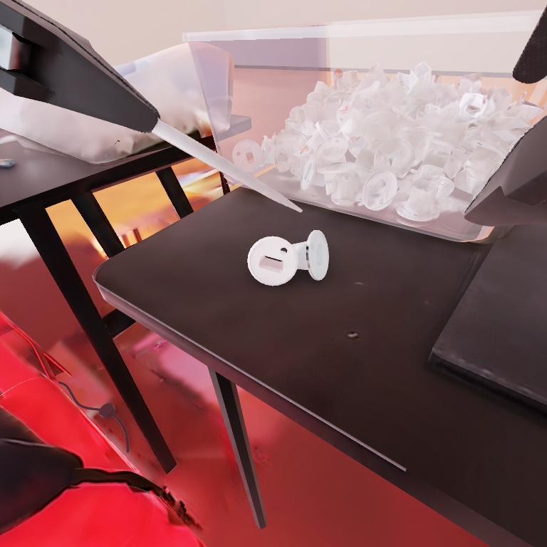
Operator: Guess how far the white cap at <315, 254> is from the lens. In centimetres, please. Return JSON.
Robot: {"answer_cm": 21.2}
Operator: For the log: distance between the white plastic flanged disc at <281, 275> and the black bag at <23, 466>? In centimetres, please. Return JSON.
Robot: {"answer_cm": 38.4}
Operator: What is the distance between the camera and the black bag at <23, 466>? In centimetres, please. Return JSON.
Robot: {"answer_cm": 35.9}
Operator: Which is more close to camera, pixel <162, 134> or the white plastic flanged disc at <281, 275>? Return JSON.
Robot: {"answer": "pixel <162, 134>"}
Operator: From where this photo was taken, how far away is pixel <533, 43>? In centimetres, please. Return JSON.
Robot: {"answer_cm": 8.4}
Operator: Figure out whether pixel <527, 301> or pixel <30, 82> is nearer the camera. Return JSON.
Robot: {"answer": "pixel <30, 82>"}
